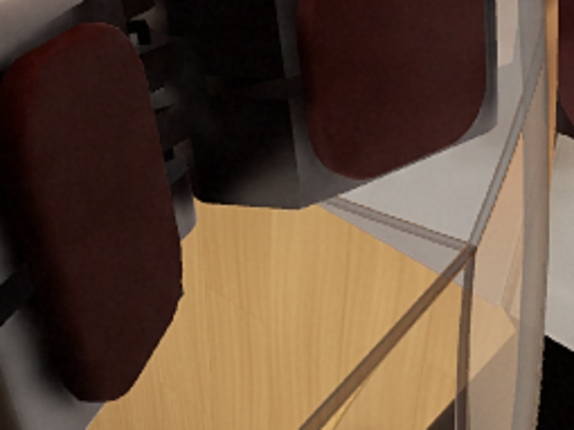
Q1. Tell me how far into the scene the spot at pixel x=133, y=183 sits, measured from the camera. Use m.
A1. roughly 0.08 m

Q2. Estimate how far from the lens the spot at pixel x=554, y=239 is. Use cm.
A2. roughly 33 cm

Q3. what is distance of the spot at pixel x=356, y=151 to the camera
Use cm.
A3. roughly 11 cm

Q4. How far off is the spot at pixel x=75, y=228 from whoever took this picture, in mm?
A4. roughly 69 mm

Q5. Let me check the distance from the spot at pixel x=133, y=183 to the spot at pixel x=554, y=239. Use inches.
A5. roughly 11 in

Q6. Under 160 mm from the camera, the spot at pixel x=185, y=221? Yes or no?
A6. yes

